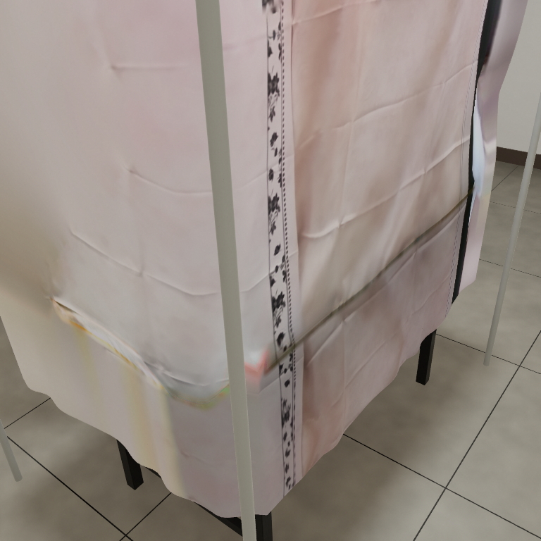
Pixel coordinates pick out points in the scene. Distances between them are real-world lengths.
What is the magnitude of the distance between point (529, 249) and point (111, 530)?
2228 mm

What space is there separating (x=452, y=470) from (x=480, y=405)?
306mm

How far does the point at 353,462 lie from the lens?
1.74 m

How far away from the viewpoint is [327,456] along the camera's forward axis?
1.77m

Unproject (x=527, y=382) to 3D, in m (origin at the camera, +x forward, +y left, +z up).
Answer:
(2.016, -0.897, -0.389)

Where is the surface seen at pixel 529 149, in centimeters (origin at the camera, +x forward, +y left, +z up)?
(167.5, -75.0, 35.0)

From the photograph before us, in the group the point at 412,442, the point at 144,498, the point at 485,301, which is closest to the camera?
the point at 144,498

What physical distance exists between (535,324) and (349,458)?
1.03 metres

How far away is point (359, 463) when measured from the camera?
1741 mm

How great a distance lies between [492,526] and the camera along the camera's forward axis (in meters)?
1.55

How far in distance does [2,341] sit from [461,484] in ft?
5.80

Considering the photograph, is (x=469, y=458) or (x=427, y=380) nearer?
(x=469, y=458)

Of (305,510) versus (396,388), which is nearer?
(305,510)

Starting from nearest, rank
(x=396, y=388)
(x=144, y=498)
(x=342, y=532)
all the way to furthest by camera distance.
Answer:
(x=342, y=532)
(x=144, y=498)
(x=396, y=388)

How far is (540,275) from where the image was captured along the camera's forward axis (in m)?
2.59

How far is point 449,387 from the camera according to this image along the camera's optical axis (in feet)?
6.58

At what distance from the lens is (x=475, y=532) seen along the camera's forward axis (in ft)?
5.04

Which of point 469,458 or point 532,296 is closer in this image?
point 469,458

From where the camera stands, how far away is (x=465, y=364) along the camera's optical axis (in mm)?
2103

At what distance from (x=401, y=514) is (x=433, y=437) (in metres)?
0.31

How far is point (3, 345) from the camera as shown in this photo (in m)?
2.28

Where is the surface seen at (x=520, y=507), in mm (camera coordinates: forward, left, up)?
(1596, -691, -654)

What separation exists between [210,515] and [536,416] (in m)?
1.09
